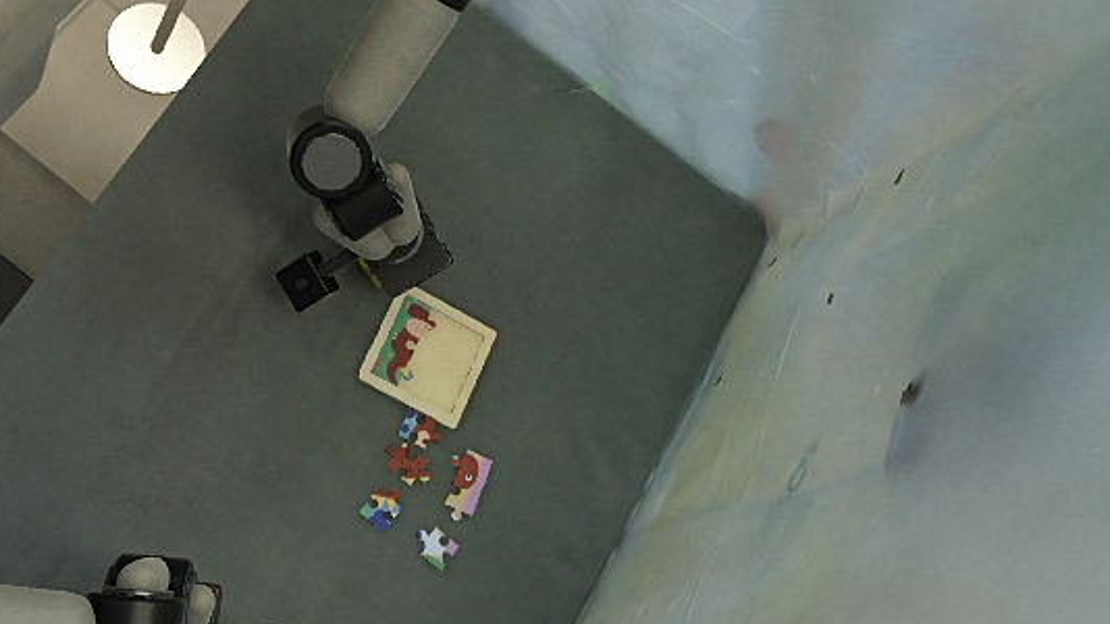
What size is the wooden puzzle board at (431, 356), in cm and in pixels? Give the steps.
Physical span ~ 11.0 cm
Opposite edges: (378, 328), (476, 380)
Apparent span = sqrt((476 - 378)**2 + (380 - 328)**2) = 111 px
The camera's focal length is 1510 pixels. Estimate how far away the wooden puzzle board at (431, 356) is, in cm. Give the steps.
Distance from the camera = focal length * physical span / apparent span = 1510 * 11.0 / 111 = 149.6 cm
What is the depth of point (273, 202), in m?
1.447
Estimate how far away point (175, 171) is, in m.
1.415
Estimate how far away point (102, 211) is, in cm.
137.8
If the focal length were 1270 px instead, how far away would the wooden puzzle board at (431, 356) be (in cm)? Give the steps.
Distance from the camera = focal length * physical span / apparent span = 1270 * 11.0 / 111 = 125.9 cm
